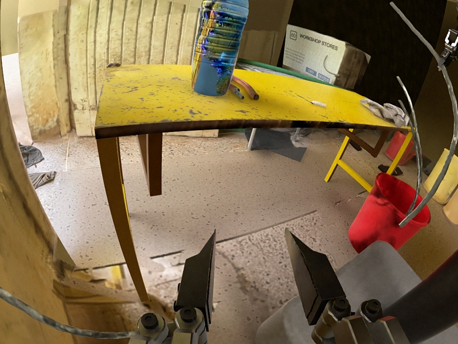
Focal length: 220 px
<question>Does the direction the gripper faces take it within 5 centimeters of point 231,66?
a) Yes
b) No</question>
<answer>b) No</answer>
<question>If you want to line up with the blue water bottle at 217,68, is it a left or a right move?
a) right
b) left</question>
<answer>b) left</answer>
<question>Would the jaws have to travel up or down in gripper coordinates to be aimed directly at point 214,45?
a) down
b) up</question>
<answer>b) up</answer>
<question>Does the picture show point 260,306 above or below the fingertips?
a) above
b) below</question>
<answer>b) below</answer>
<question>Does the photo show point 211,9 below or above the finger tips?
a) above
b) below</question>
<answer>a) above</answer>
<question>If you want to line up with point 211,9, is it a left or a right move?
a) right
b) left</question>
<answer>b) left</answer>
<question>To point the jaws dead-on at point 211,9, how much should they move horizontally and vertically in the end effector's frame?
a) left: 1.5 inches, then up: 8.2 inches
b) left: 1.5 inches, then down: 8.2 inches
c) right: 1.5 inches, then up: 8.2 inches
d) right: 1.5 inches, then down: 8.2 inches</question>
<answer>a) left: 1.5 inches, then up: 8.2 inches</answer>
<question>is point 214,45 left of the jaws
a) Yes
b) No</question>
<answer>a) Yes</answer>
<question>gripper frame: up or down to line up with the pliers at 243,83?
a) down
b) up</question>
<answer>b) up</answer>
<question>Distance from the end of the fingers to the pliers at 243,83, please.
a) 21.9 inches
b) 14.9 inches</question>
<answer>b) 14.9 inches</answer>
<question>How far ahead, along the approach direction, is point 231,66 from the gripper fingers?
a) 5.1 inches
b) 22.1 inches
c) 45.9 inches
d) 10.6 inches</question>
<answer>d) 10.6 inches</answer>
